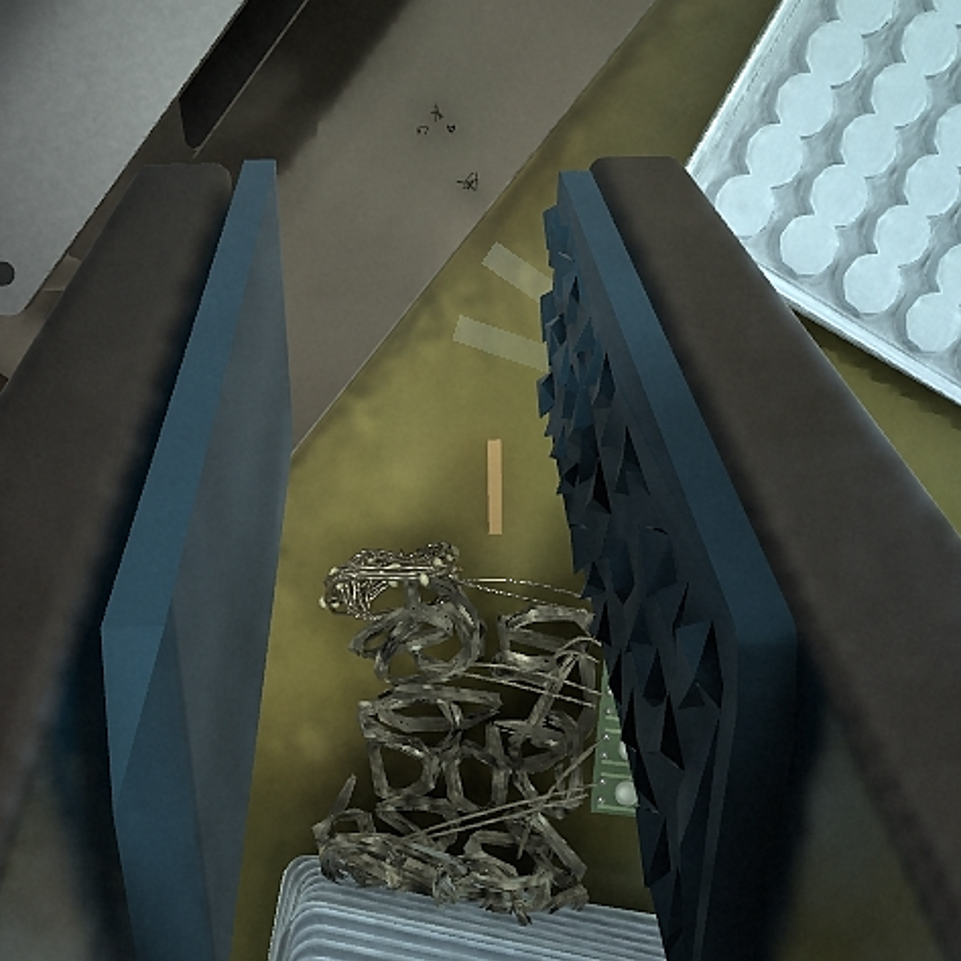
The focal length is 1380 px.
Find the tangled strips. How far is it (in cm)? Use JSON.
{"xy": [374, 866], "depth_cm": 28.3}
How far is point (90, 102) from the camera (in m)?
0.702
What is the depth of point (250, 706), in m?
0.067
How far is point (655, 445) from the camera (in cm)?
5.7
